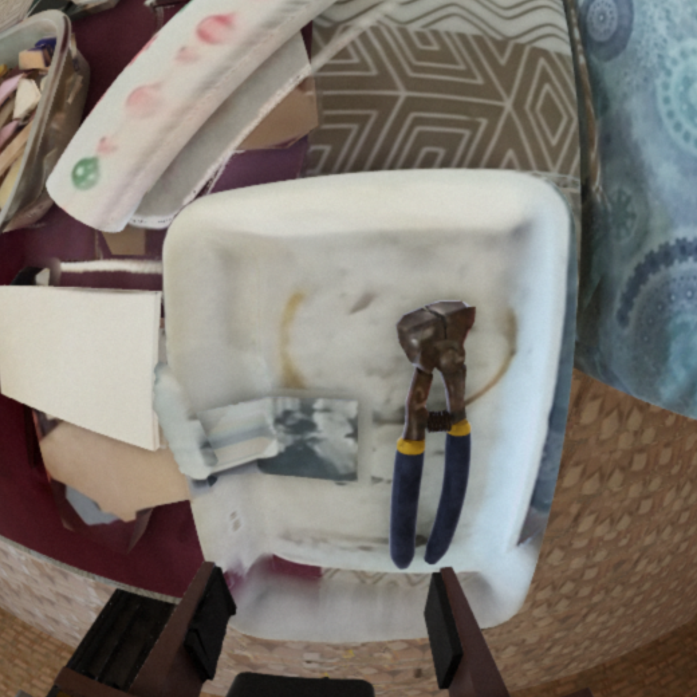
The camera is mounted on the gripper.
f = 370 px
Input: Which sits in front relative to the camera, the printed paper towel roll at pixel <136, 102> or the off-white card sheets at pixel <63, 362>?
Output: The printed paper towel roll.
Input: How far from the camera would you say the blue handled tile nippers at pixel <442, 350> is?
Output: About 0.213 m.
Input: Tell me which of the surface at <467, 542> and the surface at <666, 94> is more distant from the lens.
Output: The surface at <467, 542>.
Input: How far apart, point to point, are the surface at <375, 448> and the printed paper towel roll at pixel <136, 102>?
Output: About 0.265 m.
